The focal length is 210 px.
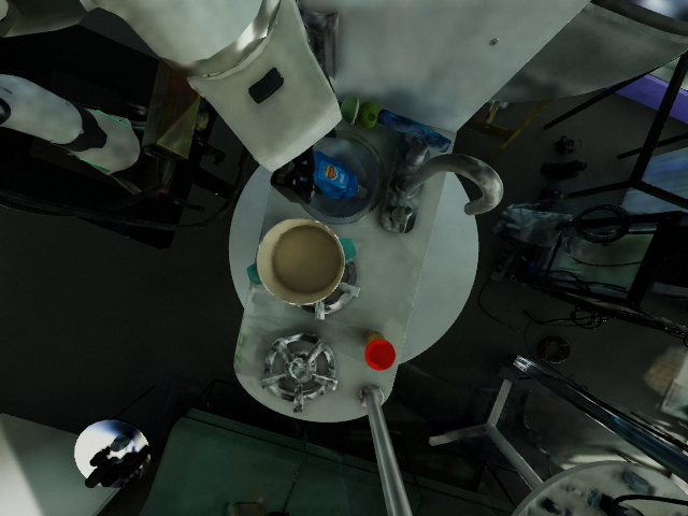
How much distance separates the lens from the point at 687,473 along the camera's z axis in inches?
31.21

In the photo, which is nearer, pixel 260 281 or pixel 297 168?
pixel 297 168

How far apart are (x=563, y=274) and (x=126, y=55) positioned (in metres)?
2.300

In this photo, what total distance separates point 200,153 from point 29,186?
0.582 m

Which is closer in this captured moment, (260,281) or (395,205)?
(260,281)

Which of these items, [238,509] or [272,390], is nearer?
[272,390]

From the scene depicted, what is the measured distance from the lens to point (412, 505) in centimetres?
125.2

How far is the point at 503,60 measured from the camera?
235 mm

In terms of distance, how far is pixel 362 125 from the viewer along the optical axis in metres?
0.350

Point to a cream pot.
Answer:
[295, 258]

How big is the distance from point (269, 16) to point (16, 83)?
761 millimetres

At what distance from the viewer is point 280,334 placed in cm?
38.3

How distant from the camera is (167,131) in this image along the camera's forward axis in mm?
167

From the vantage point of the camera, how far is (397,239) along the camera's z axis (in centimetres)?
38.1

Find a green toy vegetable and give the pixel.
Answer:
(364, 112)

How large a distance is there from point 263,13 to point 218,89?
4.5 cm

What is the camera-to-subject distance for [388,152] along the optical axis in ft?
1.219

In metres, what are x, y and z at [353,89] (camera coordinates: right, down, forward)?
(0.015, -0.267, 0.329)

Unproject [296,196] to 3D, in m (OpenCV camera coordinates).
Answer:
(-0.057, -0.074, 0.249)
